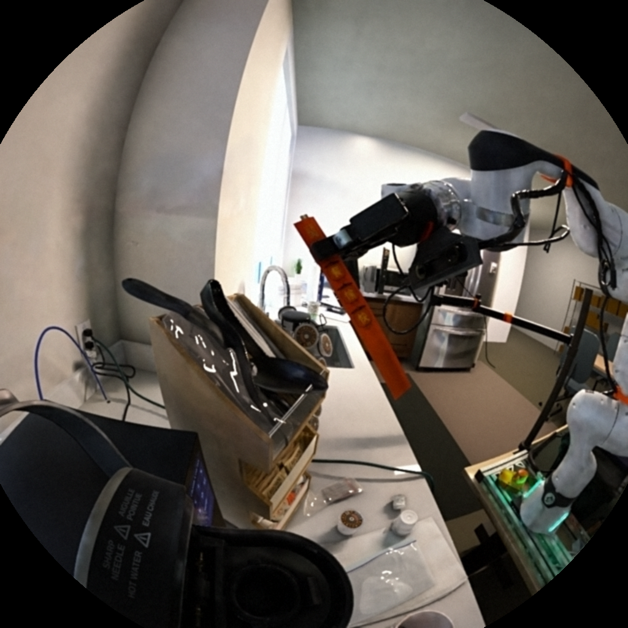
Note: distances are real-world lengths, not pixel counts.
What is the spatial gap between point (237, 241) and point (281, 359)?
73.1 cm

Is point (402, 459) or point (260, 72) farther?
point (260, 72)

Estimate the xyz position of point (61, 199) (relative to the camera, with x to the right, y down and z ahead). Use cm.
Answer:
(-69.8, -31.6, 36.3)

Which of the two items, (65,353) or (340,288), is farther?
(65,353)

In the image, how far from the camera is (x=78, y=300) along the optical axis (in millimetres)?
517

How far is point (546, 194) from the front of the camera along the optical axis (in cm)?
18.6

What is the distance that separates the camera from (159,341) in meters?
0.246

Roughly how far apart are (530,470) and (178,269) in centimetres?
138.0

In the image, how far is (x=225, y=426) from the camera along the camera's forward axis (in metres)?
0.229

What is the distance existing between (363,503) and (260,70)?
4.834ft

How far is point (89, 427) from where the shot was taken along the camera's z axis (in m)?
0.084

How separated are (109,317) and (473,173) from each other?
1.084 m

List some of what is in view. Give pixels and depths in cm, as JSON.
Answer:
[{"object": "black utensils", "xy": [235, 333], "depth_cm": 28.8}, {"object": "clear zip bag", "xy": [380, 577], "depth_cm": 22.7}, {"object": "wooden utensil organizer", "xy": [229, 431], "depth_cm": 22.9}, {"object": "white paper towel", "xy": [360, 550], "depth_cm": 30.1}, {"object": "black serving spoon", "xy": [297, 376], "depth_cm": 31.7}]

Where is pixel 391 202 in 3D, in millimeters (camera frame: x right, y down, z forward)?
(79, -113, 224)

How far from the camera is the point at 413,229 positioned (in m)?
0.274

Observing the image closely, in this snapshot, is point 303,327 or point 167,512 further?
point 303,327

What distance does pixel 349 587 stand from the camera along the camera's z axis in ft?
0.307

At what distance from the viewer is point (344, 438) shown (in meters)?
0.619
